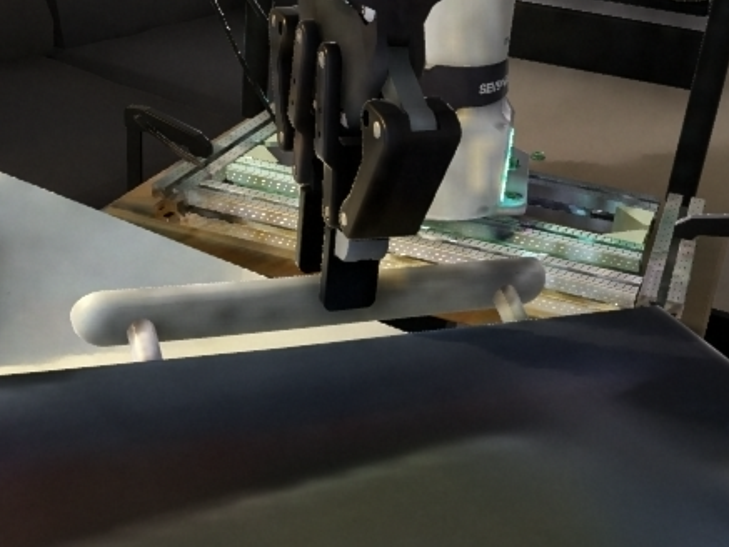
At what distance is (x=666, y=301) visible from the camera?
0.954m

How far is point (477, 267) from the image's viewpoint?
1.531 ft

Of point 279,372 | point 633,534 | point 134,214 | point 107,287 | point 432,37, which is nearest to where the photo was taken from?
point 633,534

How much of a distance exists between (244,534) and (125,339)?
0.419 feet

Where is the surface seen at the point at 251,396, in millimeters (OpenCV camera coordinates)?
(-39, 42, 379)

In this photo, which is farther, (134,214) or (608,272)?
(134,214)

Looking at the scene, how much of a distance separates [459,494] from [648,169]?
1049 millimetres

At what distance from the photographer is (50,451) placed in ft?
1.114

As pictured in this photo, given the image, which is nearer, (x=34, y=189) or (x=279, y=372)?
(x=279, y=372)

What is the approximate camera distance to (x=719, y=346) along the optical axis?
1.070 m

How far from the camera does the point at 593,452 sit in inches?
14.41

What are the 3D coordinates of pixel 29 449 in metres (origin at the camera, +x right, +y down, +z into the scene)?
(-0.103, 0.054, 0.339)

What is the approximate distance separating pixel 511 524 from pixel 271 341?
484mm

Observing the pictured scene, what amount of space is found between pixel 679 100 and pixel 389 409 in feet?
4.346

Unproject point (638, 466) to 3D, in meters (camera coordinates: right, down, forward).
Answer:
(0.090, 0.063, 0.361)

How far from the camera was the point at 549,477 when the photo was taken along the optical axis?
13.83 inches

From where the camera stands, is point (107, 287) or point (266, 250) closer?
point (107, 287)

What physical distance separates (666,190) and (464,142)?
38.9 centimetres

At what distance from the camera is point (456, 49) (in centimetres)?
93.5

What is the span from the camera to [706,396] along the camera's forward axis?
1.333 feet

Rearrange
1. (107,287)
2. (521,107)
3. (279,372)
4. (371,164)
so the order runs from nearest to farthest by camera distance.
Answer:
(371,164) < (279,372) < (107,287) < (521,107)

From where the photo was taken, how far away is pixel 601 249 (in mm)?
1012

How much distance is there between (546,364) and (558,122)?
107.8 centimetres
